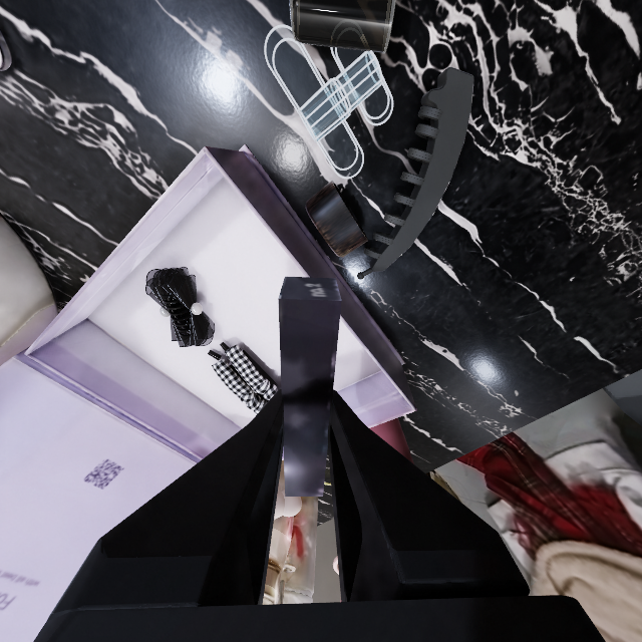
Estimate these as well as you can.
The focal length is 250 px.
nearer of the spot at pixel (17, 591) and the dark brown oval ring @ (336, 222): dark brown oval ring @ (336, 222)
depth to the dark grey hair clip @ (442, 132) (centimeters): 14.4
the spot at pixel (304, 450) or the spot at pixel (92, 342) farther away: spot at pixel (92, 342)
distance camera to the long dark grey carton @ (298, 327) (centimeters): 8.4
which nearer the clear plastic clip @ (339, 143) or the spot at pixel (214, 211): clear plastic clip @ (339, 143)
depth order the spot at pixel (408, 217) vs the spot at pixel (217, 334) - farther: spot at pixel (217, 334)
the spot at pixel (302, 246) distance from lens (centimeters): 16.7
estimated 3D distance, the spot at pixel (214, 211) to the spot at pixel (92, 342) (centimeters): 17.7
